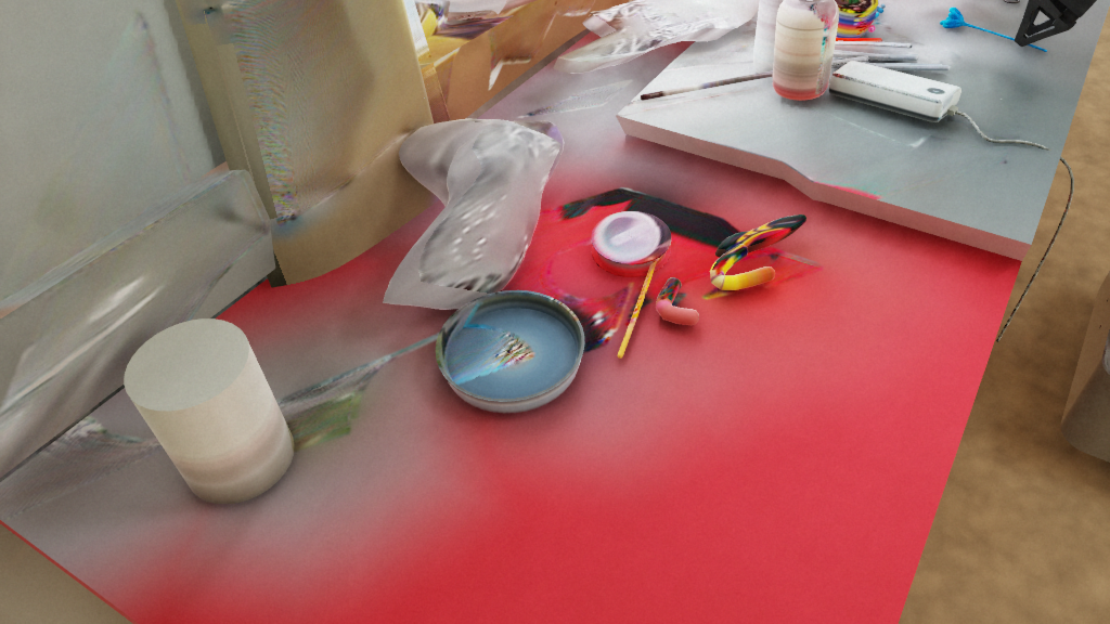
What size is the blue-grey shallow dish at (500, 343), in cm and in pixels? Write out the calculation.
Physical size: about 14.5 cm
Edge pixels: (435, 352), (582, 352)
Apparent size = 582 - 435 = 147 px
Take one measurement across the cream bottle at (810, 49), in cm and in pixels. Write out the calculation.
Physical size: about 7.0 cm
Edge pixels: (775, 47), (833, 51)
Apparent size = sqrt((833 - 775)^2 + (51 - 47)^2) = 58 px
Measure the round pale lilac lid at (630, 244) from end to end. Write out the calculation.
Physical size: about 8.7 cm
Edge pixels: (591, 244), (670, 244)
Apparent size = 670 - 591 = 79 px
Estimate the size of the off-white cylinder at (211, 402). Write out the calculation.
Physical size: about 16.5 cm
Edge pixels: (163, 330), (268, 488)
Apparent size = sqrt((268 - 163)^2 + (488 - 330)^2) = 190 px
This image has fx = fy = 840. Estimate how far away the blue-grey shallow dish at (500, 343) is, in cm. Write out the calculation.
Distance = focal length * physical size / apparent size = 840 * 14.5 / 147 = 82.9 cm
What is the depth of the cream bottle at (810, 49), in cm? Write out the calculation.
Distance = focal length * physical size / apparent size = 840 * 7.0 / 58 = 101.4 cm
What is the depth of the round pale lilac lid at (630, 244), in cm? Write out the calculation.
Distance = focal length * physical size / apparent size = 840 * 8.7 / 79 = 92.5 cm
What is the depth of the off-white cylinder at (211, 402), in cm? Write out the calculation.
Distance = focal length * physical size / apparent size = 840 * 16.5 / 190 = 72.9 cm
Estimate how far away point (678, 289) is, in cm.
88.4
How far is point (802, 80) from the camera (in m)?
1.045
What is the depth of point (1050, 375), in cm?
171.6
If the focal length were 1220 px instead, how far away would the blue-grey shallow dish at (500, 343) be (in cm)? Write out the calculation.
Distance = focal length * physical size / apparent size = 1220 * 14.5 / 147 = 120.3 cm
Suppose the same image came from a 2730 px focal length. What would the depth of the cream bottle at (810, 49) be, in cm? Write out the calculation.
Distance = focal length * physical size / apparent size = 2730 * 7.0 / 58 = 329.5 cm
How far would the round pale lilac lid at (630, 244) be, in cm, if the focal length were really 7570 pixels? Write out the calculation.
Distance = focal length * physical size / apparent size = 7570 * 8.7 / 79 = 833.7 cm
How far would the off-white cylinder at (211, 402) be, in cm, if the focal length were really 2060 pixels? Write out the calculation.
Distance = focal length * physical size / apparent size = 2060 * 16.5 / 190 = 178.9 cm
